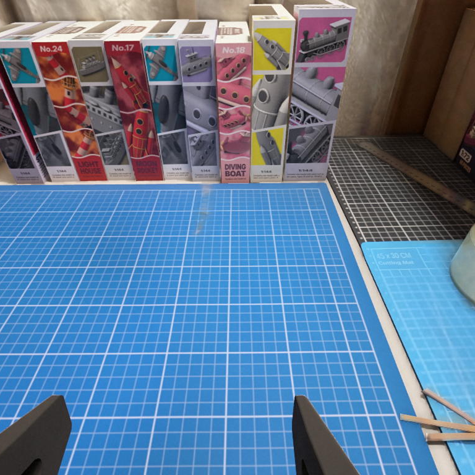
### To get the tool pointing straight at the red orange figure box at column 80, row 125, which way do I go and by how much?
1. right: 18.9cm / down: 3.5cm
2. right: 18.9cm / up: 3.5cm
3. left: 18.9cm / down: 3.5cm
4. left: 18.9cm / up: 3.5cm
4

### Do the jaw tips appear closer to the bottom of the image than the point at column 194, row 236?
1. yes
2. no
1

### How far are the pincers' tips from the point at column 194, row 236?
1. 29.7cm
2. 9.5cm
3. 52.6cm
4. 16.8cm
1

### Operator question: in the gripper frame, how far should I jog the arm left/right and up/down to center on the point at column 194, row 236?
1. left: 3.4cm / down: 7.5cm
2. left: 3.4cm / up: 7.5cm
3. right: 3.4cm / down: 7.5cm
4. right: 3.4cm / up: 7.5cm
1

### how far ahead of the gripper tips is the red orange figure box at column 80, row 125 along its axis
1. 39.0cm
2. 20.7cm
1

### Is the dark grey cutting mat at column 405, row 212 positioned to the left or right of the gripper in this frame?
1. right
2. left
1

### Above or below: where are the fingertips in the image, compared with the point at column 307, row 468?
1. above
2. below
1

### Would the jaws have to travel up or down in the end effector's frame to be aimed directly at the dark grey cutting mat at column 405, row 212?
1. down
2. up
1

